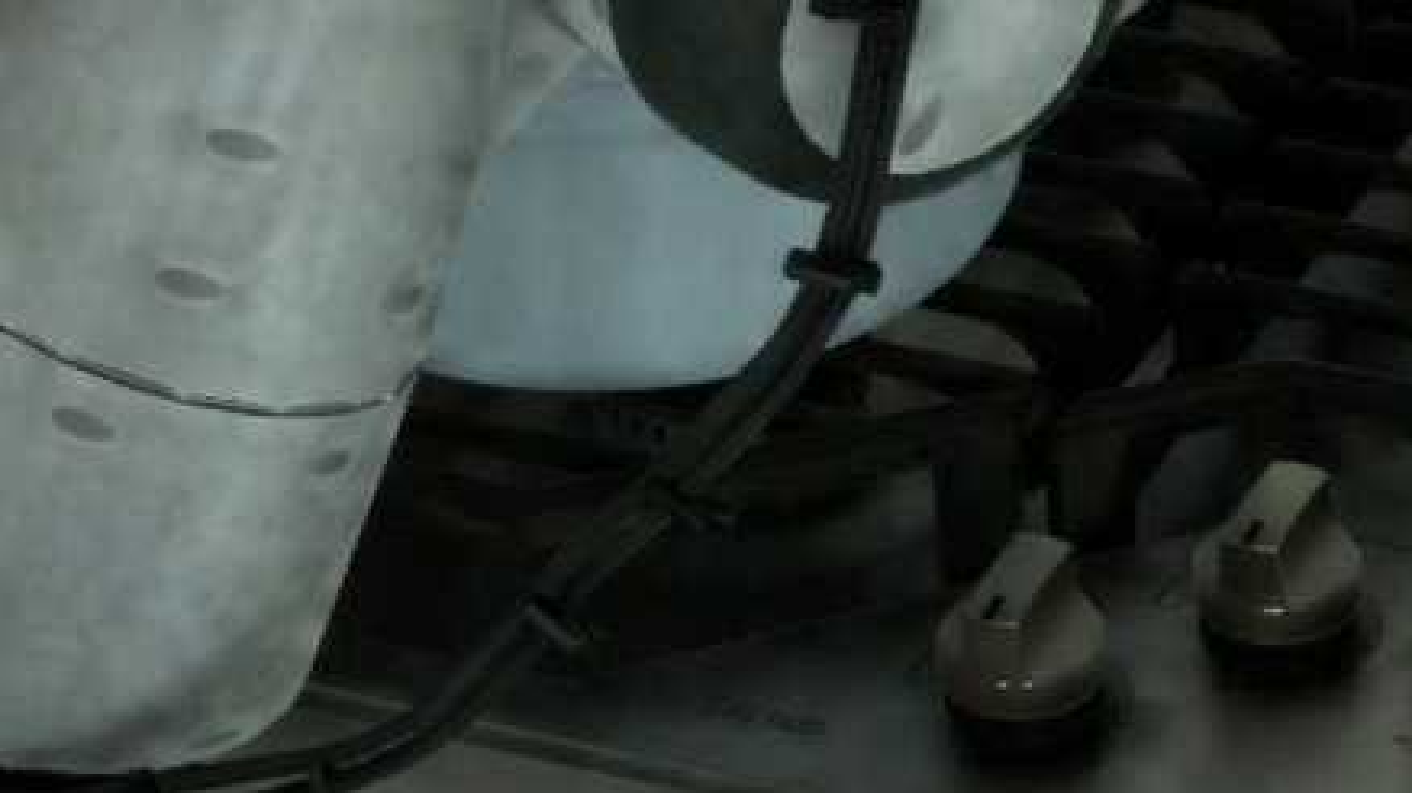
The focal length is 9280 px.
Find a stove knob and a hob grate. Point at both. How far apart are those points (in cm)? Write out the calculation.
Stove knob: pixel (1017, 639), depth ~ 228.8 cm
Hob grate: pixel (1088, 494), depth ~ 237.8 cm
Offset in the image plane ~ 4.1 cm
Depth offset = 237.8 - 228.8 = 9.0 cm
Total distance = sqrt(offset in the image plane**2 + depth offset**2) = sqrt(4.1**2 + 9.0**2) = 9.9 cm
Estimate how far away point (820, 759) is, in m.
2.31
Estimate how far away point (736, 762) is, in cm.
230.8
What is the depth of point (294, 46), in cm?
174.7
